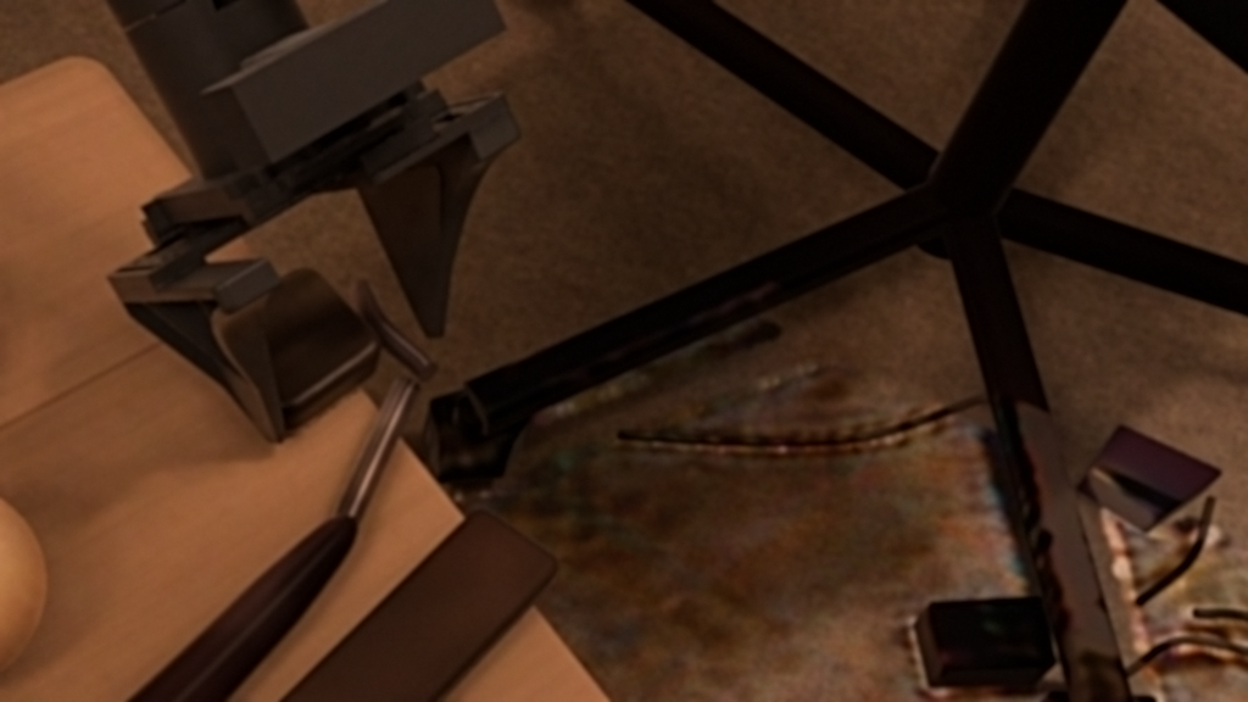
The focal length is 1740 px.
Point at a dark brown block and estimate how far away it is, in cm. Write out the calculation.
Location: (466, 570)
Edge pixels: (385, 597), (465, 678)
Apparent size = sqrt((465 - 385)^2 + (678 - 597)^2) = 114 px
Real size: about 3.9 cm
Distance = focal length * real size / apparent size = 1740 * 3.9 / 114 = 59.5 cm
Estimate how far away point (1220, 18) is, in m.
0.899
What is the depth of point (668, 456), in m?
1.222
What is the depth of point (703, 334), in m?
1.174
